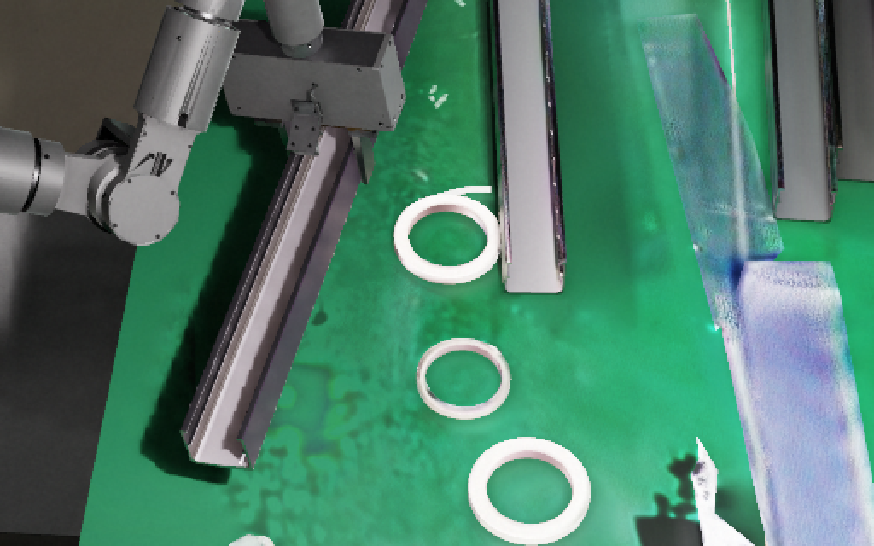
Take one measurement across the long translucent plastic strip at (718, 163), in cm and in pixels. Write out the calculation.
True size: about 8.9 cm
Edges: (674, 175), (757, 153)
Apparent size = sqrt((757 - 674)^2 + (175 - 153)^2) = 86 px
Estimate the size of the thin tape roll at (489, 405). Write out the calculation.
True size: about 8.6 cm
Edges: (416, 378), (510, 378)
Apparent size = 510 - 416 = 94 px
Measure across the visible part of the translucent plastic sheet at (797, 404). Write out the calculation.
True size: about 11.4 cm
Edges: (739, 415), (856, 395)
Apparent size = sqrt((856 - 739)^2 + (415 - 395)^2) = 119 px
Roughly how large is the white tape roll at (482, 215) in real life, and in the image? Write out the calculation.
True size: about 10.5 cm
Edges: (396, 252), (499, 225)
Apparent size = sqrt((499 - 396)^2 + (252 - 225)^2) = 106 px
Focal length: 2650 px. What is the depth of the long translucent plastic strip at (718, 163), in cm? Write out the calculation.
Distance from the camera = focal length * true size / apparent size = 2650 * 8.9 / 86 = 274.2 cm
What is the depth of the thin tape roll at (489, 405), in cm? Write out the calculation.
Distance from the camera = focal length * true size / apparent size = 2650 * 8.6 / 94 = 242.4 cm
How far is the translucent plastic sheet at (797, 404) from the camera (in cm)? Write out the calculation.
Distance from the camera = focal length * true size / apparent size = 2650 * 11.4 / 119 = 253.9 cm
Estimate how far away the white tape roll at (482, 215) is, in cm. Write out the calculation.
Distance from the camera = focal length * true size / apparent size = 2650 * 10.5 / 106 = 262.5 cm
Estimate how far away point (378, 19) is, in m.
2.60
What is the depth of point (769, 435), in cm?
241.3
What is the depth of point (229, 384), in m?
2.33
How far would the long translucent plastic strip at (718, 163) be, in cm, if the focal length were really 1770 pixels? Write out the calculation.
Distance from the camera = focal length * true size / apparent size = 1770 * 8.9 / 86 = 183.2 cm
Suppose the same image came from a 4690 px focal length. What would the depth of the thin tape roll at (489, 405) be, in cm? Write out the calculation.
Distance from the camera = focal length * true size / apparent size = 4690 * 8.6 / 94 = 429.1 cm
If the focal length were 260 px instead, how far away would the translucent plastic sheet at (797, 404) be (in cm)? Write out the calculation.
Distance from the camera = focal length * true size / apparent size = 260 * 11.4 / 119 = 24.9 cm
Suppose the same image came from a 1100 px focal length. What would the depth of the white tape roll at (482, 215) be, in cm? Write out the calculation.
Distance from the camera = focal length * true size / apparent size = 1100 * 10.5 / 106 = 109.0 cm
